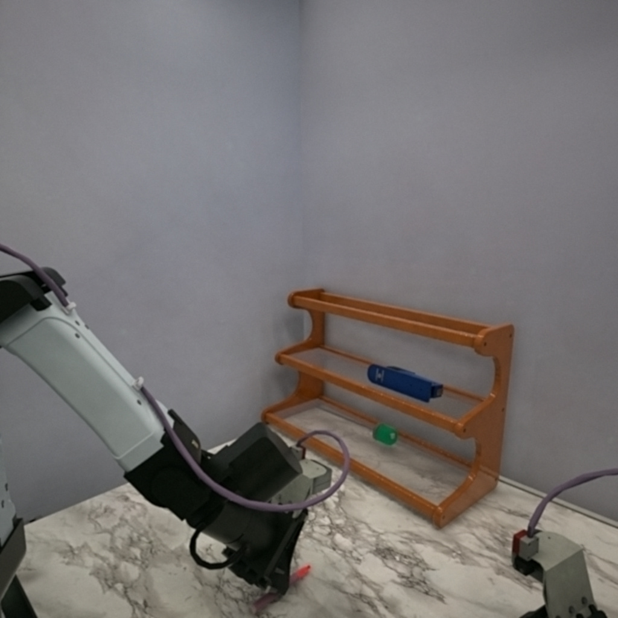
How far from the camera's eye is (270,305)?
3.678 ft

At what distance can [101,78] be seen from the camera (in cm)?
78.6

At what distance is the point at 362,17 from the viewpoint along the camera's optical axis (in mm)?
960

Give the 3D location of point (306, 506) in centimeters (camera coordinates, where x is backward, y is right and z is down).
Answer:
(-42.3, -0.2, 18.2)

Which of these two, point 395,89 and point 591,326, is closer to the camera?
point 591,326

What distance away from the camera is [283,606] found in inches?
22.98

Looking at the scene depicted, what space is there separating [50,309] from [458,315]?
2.360 ft

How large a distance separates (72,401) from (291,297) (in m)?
0.674

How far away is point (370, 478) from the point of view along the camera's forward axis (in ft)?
2.730

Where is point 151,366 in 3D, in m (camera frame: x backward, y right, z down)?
(-0.916, -0.314, 0.114)

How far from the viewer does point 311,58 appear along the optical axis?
1071 mm

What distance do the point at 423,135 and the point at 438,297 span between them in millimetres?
321

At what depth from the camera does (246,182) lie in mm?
1027

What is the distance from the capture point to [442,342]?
93.4cm

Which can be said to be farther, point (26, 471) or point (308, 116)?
point (308, 116)

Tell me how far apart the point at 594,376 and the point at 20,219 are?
956 mm

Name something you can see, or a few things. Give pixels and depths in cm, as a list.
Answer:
- shelf [416, 460]: 88.5 cm
- blue stapler [392, 381]: 87.4 cm

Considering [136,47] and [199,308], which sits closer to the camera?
[136,47]
